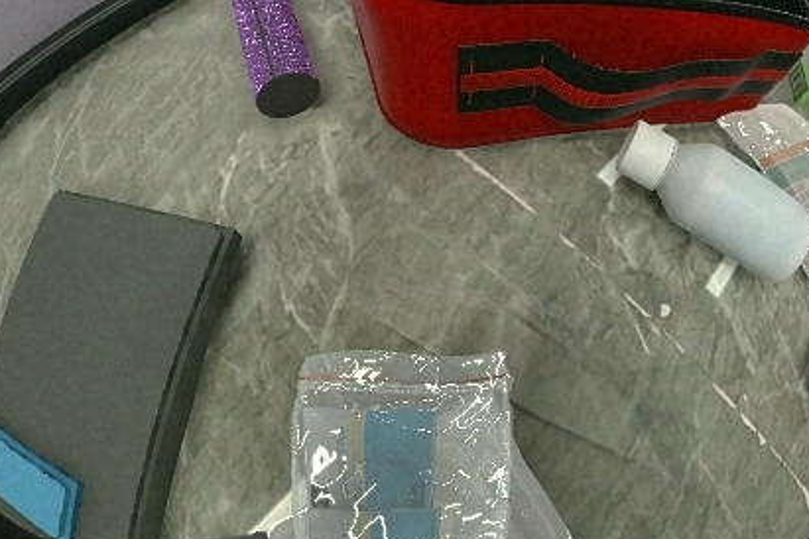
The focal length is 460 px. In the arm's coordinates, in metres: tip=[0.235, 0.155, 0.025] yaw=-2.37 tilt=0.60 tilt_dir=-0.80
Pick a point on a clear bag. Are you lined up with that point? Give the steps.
Clear bag: pixel (406, 435)
Going straight down, the gripper lands at: (408, 514)
Error right in the image ≈ -0.002 m
Error up in the image ≈ 0.027 m
Image right, in the arm's axes = (cos(yaw), sin(yaw)) = (cos(-2.37), sin(-2.37)) = (-0.717, -0.697)
Image up, in the arm's axes = (-sin(yaw), cos(yaw)) = (0.697, -0.717)
Move = error right * image right + error up * image up = -0.002 * (-0.717, -0.697) + 0.027 * (0.697, -0.717) = (0.020, -0.018) m
Goal = tip + move = (0.235, 0.155) + (0.020, -0.018) = (0.255, 0.137) m
Distance to move = sqrt(0.020^2 + (-0.018)^2) = 0.027 m
Lined up (within 0.02 m)? 0.027 >= 0.02, so no
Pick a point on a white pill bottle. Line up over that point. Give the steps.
White pill bottle: pixel (717, 183)
Going straight down, the gripper lands at: (408, 514)
Error right in the image ≈ 0.131 m
Error up in the image ≈ 0.128 m
Image right, in the arm's axes = (cos(yaw), sin(yaw)) = (cos(-2.37), sin(-2.37)) = (-0.717, -0.697)
Image up, in the arm's axes = (-sin(yaw), cos(yaw)) = (0.697, -0.717)
Move = error right * image right + error up * image up = 0.131 * (-0.717, -0.697) + 0.128 * (0.697, -0.717) = (-0.005, -0.183) m
Goal = tip + move = (0.235, 0.155) + (-0.005, -0.183) = (0.230, -0.028) m
Distance to move = sqrt((-0.005)^2 + (-0.183)^2) = 0.183 m
Lined up before moving (within 0.02 m)? 0.183 >= 0.02, so no
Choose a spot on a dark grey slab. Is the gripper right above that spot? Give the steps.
Dark grey slab: pixel (93, 341)
Going straight down, the gripper lands at: (408, 514)
Error right in the image ≈ -0.144 m
Error up in the image ≈ 0.060 m
Image right, in the arm's axes = (cos(yaw), sin(yaw)) = (cos(-2.37), sin(-2.37)) = (-0.717, -0.697)
Image up, in the arm's axes = (-sin(yaw), cos(yaw)) = (0.697, -0.717)
Move = error right * image right + error up * image up = -0.144 * (-0.717, -0.697) + 0.060 * (0.697, -0.717) = (0.145, 0.057) m
Goal = tip + move = (0.235, 0.155) + (0.145, 0.057) = (0.380, 0.212) m
Distance to move = sqrt(0.145^2 + 0.057^2) = 0.156 m
Lined up (within 0.02 m)? 0.156 >= 0.02, so no
